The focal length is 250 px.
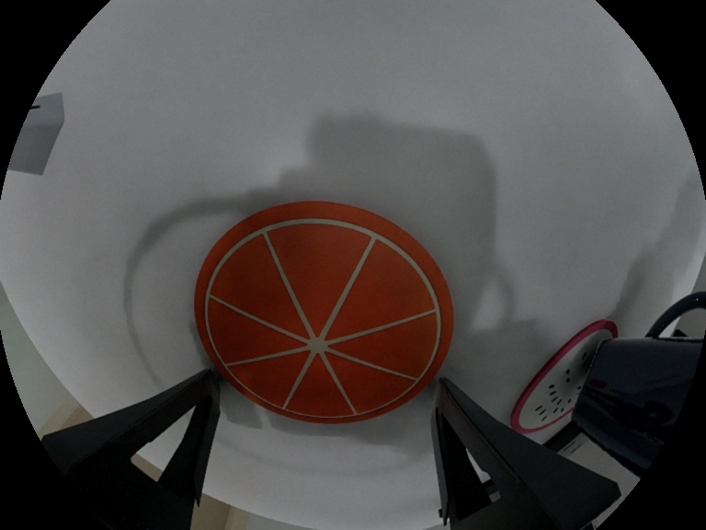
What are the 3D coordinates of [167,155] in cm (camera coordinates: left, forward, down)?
(6.5, 6.4, -3.8)

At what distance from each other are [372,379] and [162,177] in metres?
0.111

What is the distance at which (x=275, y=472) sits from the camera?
13.0 centimetres

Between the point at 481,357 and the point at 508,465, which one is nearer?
the point at 508,465

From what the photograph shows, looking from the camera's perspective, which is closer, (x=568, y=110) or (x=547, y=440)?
(x=568, y=110)

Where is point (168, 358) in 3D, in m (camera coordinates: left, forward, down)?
(0.092, 0.093, 0.047)

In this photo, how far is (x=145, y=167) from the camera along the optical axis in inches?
2.54

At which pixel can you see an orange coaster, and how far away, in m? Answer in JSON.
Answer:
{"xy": [330, 337], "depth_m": 0.083}

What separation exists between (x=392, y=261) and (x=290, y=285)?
3.3 centimetres

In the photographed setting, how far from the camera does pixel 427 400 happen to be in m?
0.100

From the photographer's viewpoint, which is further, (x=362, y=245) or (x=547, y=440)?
(x=547, y=440)

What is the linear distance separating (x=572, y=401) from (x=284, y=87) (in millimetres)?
246

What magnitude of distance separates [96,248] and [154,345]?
0.188 ft

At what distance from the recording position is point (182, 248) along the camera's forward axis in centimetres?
7.5

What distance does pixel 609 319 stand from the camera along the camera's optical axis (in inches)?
3.54

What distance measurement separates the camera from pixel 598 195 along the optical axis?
0.223 ft

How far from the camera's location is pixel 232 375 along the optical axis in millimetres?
91

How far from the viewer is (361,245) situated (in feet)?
0.237
